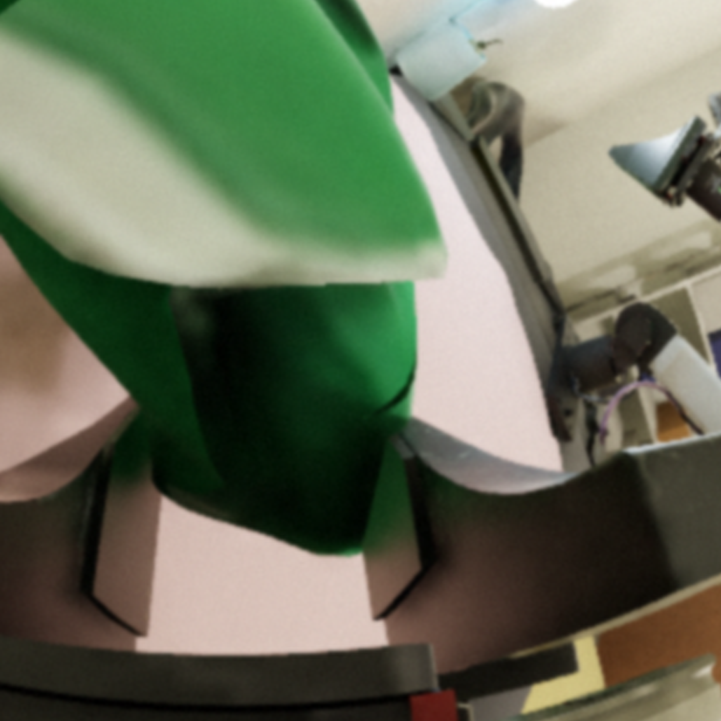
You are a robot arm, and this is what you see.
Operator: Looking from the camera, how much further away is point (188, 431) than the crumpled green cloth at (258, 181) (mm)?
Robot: 32 mm.
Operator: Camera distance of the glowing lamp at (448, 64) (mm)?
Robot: 543 mm.
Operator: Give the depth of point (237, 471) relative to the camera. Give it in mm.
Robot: 82 mm.
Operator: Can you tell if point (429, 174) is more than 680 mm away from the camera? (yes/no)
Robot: No.
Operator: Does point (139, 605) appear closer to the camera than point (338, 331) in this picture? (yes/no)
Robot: No.
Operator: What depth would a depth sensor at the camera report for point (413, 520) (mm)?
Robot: 87 mm.
